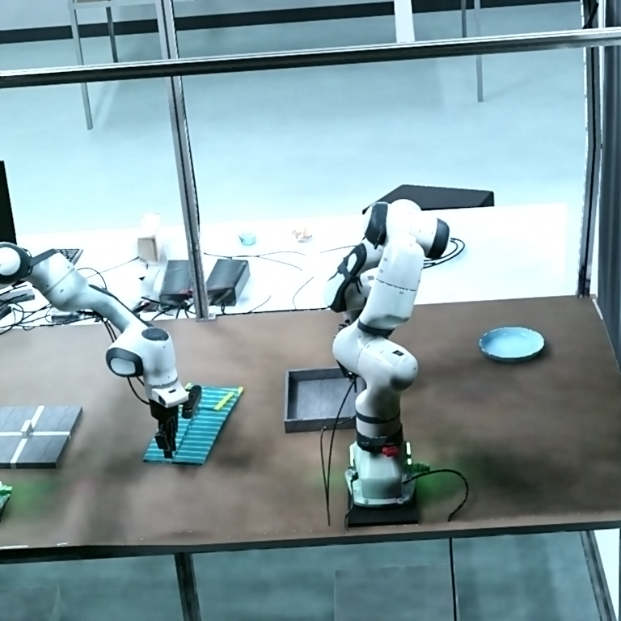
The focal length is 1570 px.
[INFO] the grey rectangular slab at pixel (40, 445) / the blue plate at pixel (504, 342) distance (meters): 1.4
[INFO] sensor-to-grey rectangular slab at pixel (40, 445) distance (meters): 4.3
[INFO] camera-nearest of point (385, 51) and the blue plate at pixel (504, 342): point (385, 51)
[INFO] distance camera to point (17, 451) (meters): 4.3
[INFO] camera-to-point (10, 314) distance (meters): 5.1
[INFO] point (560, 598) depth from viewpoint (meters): 4.7
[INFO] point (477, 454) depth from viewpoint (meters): 4.1
